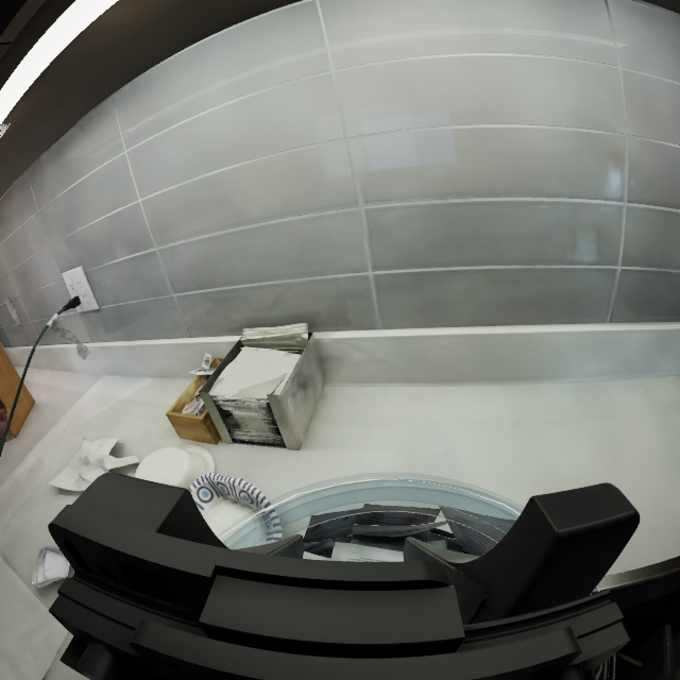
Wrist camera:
[INFO] the folded napkins at <288, 337> vs the spot at <302, 165> depth delta: 5 inches
[INFO] proximity winner the spot at <232, 417> vs the spot at <362, 389>: the spot at <232, 417>
[INFO] the crumpled white paper at <83, 473> camera distance: 18 inches
[INFO] viewer distance to the metal napkin holder at <308, 374>: 21 inches
